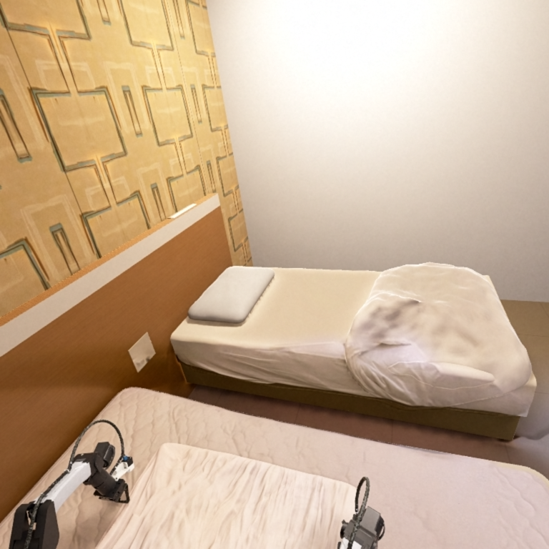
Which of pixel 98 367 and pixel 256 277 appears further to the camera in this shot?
pixel 256 277

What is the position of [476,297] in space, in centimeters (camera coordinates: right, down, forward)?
(115.5, 12.9, 186.9)

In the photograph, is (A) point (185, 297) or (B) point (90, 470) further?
(A) point (185, 297)

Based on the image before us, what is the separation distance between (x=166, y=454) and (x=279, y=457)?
47.8cm

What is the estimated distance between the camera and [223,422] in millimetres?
1500

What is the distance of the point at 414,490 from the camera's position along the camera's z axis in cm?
115.1

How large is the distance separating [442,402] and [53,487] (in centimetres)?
166.8

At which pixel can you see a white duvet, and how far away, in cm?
(404, 311), 176.5 cm

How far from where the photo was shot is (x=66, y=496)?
0.962m

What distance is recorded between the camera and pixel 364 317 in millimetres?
1699

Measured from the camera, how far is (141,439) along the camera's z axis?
1.474m

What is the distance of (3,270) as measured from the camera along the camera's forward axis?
1.314 metres

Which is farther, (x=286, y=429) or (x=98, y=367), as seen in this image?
(x=98, y=367)

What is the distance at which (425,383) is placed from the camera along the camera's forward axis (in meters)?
1.678

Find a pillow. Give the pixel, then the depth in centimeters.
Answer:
(219, 300), 223.7 centimeters

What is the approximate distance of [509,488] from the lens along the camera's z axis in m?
1.120

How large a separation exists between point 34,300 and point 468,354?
80.37 inches

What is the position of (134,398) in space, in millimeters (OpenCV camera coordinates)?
(-732, 646, 1702)

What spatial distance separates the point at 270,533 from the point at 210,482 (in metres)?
0.295
